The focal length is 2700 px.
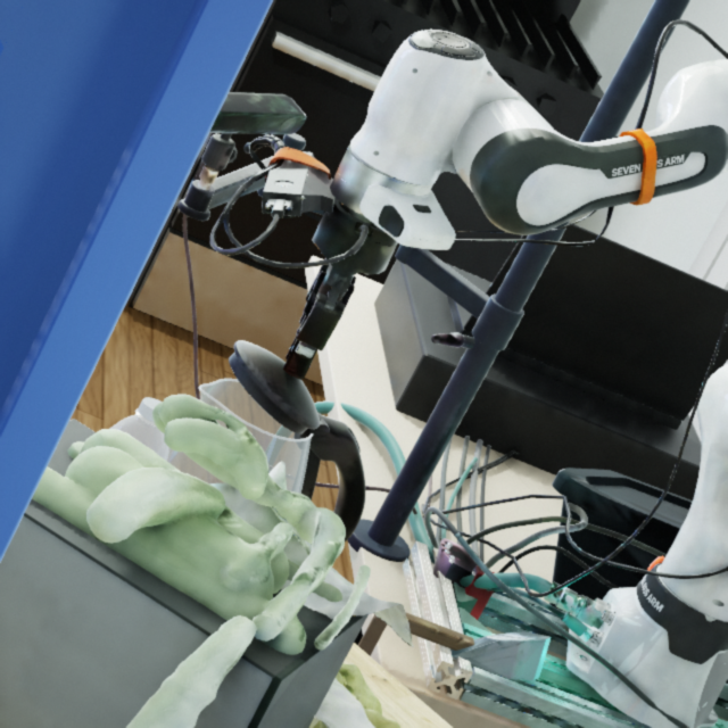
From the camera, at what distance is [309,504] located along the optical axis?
7.732ft

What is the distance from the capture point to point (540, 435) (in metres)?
3.577

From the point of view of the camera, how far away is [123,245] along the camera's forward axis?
133.4 centimetres

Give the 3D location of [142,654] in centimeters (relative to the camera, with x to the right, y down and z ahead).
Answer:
(-17.9, 23.6, 218.6)

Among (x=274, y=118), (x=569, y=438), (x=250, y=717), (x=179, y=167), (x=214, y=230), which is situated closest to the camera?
(x=179, y=167)

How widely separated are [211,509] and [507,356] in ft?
4.700

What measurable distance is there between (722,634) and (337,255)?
686 millimetres

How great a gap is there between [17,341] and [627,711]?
1667 millimetres

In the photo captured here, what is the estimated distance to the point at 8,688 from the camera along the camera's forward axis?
2.237m

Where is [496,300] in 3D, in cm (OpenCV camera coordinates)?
(14.9, -7.1, 303.1)

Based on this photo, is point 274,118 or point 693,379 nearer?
point 274,118

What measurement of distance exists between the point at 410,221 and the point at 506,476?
3.598 ft

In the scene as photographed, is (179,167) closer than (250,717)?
Yes

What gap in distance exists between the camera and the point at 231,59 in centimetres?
130.1

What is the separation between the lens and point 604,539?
3130 millimetres

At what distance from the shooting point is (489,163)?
96.34 inches

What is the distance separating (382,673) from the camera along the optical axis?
8.853ft

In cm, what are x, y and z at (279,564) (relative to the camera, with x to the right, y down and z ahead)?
(-7.1, 16.9, 226.4)

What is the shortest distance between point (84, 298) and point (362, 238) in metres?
1.152

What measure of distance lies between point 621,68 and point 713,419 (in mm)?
392

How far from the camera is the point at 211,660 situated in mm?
2118

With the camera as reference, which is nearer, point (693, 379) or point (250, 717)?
point (250, 717)

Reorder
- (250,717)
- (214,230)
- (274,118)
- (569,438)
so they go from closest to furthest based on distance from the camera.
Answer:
(250,717) < (214,230) < (274,118) < (569,438)
